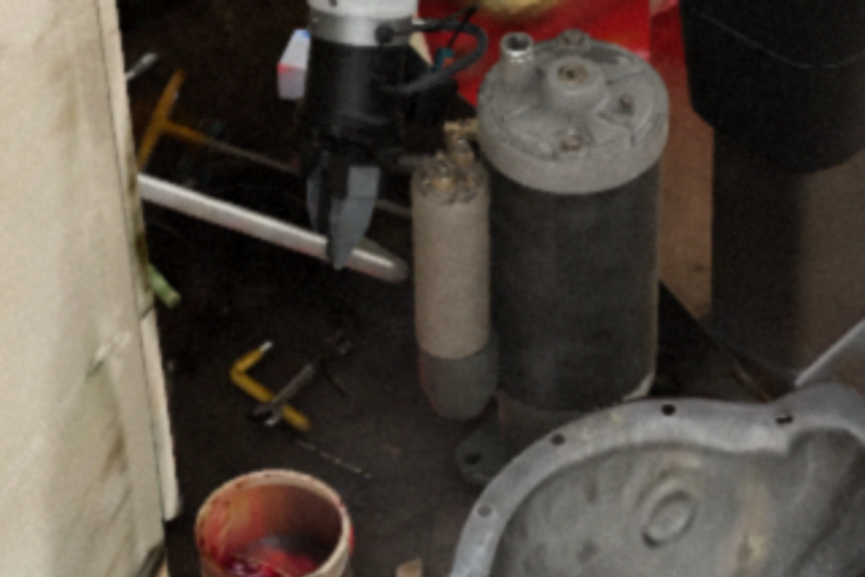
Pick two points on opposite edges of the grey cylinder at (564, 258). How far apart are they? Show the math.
Physical size ≈ 18.0 cm
Endpoints: (415, 258), (659, 258)
Apparent size = 659 - 415 = 244 px
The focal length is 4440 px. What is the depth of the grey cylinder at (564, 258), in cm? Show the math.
Distance from the camera = focal length · physical size / apparent size = 4440 · 18.0 / 244 = 327.5 cm
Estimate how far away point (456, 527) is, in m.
3.38
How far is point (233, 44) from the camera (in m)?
3.76
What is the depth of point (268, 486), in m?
3.18
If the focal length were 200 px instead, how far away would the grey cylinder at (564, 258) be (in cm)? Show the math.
Distance from the camera = focal length · physical size / apparent size = 200 · 18.0 / 244 = 14.8 cm
